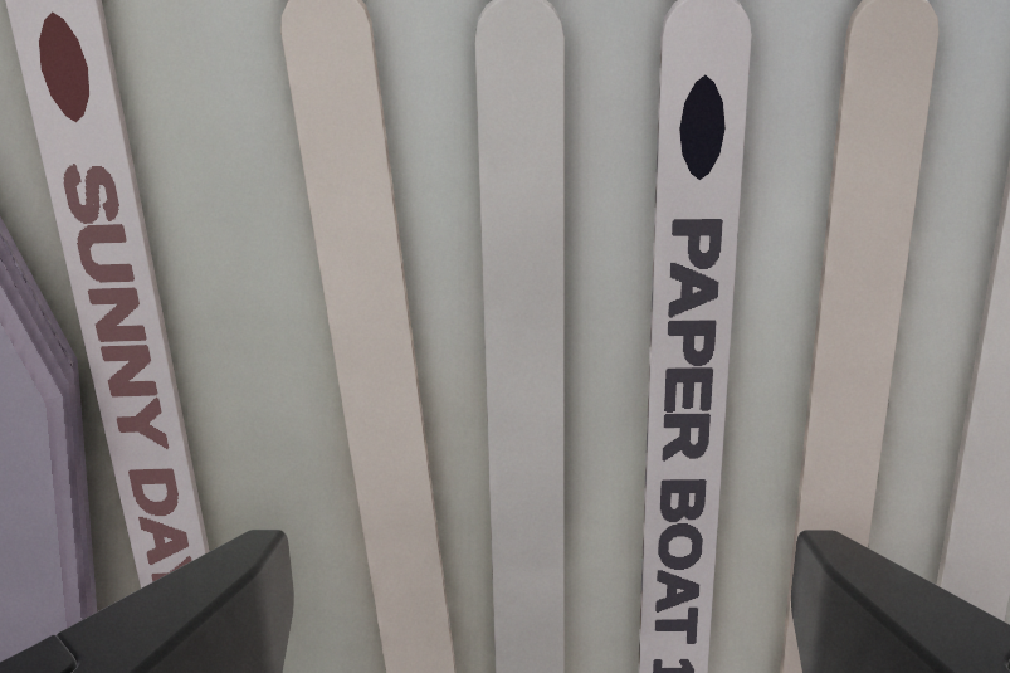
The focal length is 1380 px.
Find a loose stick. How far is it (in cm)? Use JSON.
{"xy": [149, 398], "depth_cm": 17.4}
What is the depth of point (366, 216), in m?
0.161
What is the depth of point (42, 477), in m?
0.169
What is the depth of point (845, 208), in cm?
16.1
